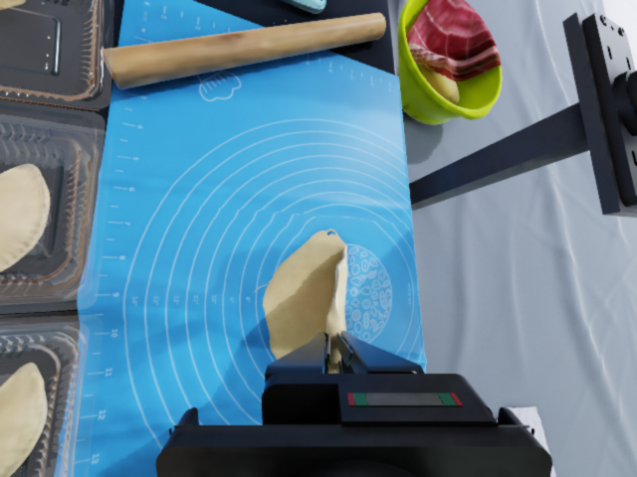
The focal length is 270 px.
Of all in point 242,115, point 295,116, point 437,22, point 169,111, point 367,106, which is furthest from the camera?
point 437,22

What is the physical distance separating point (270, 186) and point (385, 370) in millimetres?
186

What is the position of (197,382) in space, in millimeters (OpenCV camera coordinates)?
(-88, 105, 198)

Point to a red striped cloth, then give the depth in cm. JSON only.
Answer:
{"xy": [432, 44], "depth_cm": 62.3}

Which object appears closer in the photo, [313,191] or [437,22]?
[313,191]

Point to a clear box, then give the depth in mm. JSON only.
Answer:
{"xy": [82, 429], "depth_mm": 153}

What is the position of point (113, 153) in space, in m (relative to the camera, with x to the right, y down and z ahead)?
(-0.150, -0.063, 0.199)

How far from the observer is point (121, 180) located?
0.644ft

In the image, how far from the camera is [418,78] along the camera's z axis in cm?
51.2

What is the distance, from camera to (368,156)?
0.29m

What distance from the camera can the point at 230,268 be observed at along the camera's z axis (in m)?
0.22

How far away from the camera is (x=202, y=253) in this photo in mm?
212

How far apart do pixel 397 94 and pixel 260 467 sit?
35.9cm

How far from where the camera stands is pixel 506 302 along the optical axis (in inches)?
25.22

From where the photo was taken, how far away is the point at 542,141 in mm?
318

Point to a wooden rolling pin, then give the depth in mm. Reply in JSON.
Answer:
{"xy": [210, 55], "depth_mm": 217}

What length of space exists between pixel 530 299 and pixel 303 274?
0.71m

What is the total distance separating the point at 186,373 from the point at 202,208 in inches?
4.88

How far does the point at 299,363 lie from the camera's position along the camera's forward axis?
3.97 inches

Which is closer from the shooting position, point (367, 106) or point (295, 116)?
point (295, 116)
